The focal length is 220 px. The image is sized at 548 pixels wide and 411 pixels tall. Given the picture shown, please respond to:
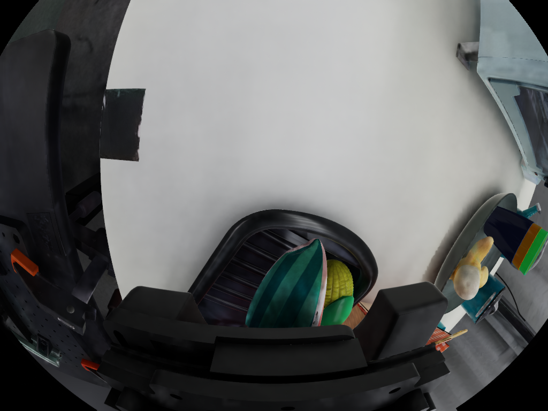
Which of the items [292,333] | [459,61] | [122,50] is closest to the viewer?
[292,333]

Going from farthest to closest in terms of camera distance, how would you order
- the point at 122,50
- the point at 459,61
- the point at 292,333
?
the point at 459,61 > the point at 122,50 > the point at 292,333

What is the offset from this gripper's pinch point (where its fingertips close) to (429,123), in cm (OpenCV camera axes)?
(14.0, -16.8, 0.9)

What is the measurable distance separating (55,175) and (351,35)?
247 mm

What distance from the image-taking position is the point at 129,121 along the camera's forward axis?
0.114 metres

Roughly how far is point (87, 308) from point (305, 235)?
0.201 meters

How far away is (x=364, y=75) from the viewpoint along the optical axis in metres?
0.128

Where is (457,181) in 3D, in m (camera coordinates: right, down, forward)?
(0.220, -0.028, 0.190)

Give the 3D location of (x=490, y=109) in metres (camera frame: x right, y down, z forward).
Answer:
(0.282, -0.125, 0.157)

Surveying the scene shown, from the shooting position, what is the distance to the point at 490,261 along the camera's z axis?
283 millimetres

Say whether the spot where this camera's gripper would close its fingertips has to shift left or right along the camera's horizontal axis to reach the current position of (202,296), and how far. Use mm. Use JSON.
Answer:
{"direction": "left", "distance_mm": 59}

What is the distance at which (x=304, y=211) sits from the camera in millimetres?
167

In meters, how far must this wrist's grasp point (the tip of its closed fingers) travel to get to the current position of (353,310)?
0.129

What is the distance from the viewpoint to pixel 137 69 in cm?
10.1

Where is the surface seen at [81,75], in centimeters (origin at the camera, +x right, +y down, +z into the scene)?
(-89.3, -60.5, 57.6)

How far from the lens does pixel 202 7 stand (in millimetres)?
91

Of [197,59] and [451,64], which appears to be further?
[451,64]

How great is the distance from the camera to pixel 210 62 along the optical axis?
0.110 meters

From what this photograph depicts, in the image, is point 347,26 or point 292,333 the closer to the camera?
point 292,333

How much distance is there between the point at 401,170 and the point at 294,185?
0.334 feet

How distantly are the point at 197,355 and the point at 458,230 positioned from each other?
1.129ft

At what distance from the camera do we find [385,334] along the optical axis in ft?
0.145

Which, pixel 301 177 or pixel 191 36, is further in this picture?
pixel 301 177

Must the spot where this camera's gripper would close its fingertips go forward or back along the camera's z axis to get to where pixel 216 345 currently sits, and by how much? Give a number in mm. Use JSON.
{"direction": "back", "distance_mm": 108}

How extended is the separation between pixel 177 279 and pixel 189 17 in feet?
0.680

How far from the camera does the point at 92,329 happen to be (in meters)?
0.163

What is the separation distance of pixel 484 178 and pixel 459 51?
183mm
